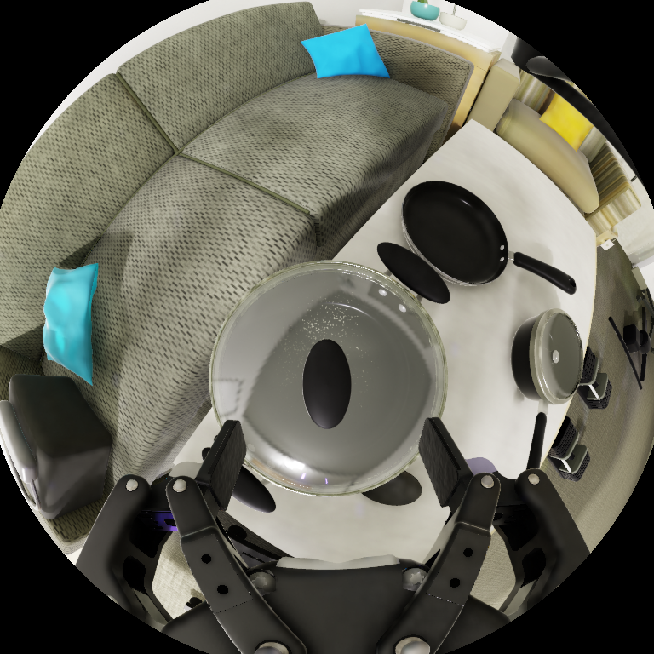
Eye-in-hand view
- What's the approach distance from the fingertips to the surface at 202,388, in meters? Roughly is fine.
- Approximately 0.28 m.
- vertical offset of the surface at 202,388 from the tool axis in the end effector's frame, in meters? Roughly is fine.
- Down by 0.17 m.
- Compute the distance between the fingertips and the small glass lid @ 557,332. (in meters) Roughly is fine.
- Approximately 0.39 m.
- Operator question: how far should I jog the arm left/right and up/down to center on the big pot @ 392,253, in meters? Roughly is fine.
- Right by 0.07 m, up by 0.08 m.
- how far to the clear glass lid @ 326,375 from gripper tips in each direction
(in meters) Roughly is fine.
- Left by 0.00 m, up by 0.00 m, forward by 0.05 m.
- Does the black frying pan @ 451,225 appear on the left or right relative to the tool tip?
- Right.
